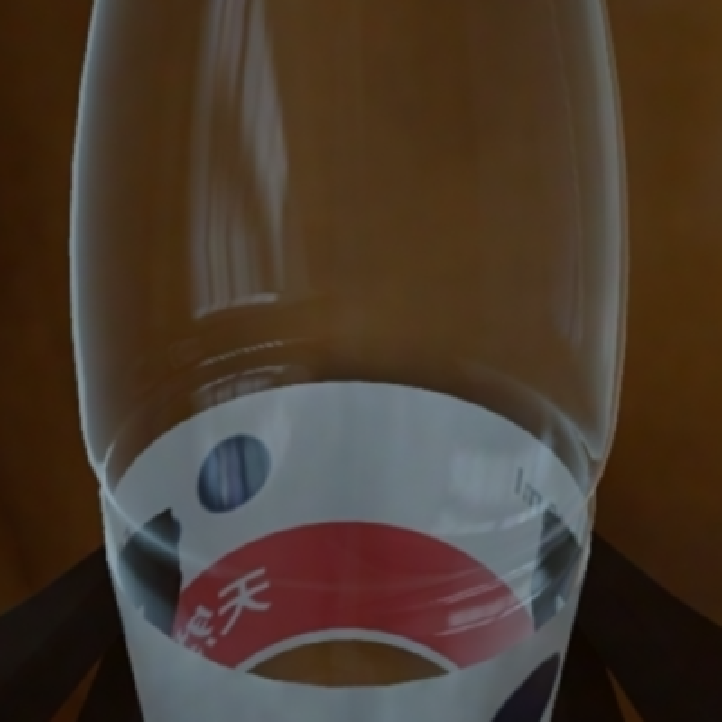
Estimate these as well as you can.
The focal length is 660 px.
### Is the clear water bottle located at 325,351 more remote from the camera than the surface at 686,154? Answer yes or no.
no

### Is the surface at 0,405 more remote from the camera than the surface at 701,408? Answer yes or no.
yes

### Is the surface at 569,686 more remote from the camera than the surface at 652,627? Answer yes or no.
yes

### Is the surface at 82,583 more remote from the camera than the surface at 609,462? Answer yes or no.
no

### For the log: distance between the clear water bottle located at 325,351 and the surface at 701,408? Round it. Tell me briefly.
8 cm or so.

